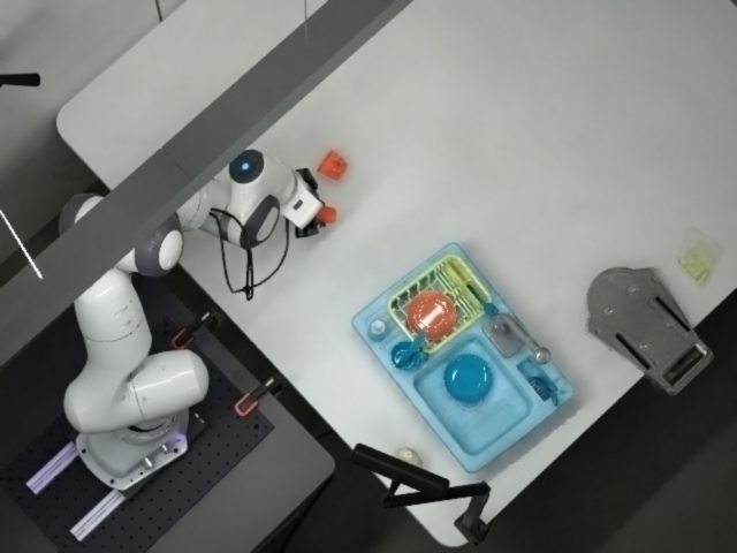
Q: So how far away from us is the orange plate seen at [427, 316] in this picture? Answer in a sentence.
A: From the look of it, the orange plate seen at [427, 316] is 13.8 ft from the camera.
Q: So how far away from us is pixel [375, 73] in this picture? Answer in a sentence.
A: From the look of it, pixel [375, 73] is 14.4 ft from the camera.
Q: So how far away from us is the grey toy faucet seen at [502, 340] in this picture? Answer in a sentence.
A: From the look of it, the grey toy faucet seen at [502, 340] is 13.6 ft from the camera.
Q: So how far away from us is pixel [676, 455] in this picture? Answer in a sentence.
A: From the look of it, pixel [676, 455] is 16.0 ft from the camera.
